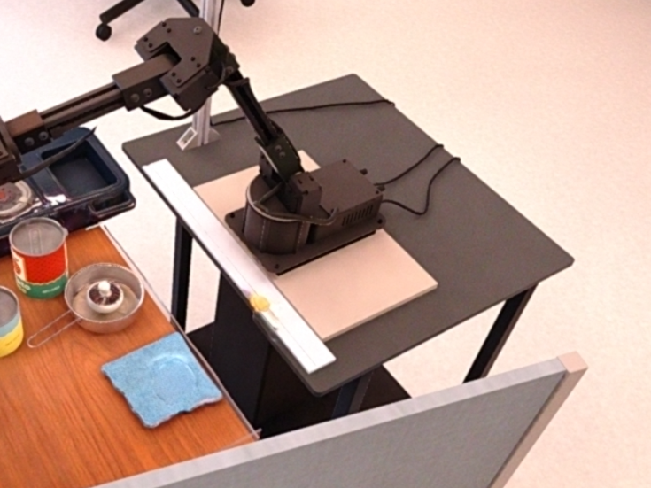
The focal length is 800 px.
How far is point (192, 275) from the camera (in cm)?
203.0
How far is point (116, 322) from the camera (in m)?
0.966
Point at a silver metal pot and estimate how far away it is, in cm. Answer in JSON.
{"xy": [109, 272], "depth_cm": 102.6}
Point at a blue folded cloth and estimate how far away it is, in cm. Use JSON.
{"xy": [172, 377], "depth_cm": 93.4}
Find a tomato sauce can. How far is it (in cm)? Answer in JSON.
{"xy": [45, 251], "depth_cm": 96.2}
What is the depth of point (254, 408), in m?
1.502
